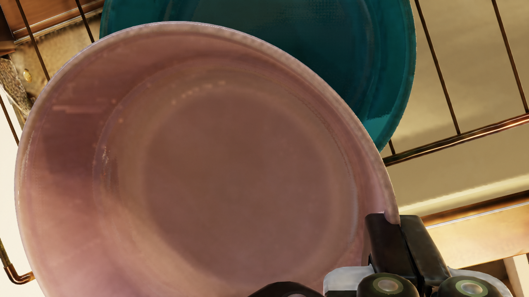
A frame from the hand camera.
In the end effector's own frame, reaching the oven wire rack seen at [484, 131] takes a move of 2.0 inches right, 0.4 inches up and 3.4 inches forward.
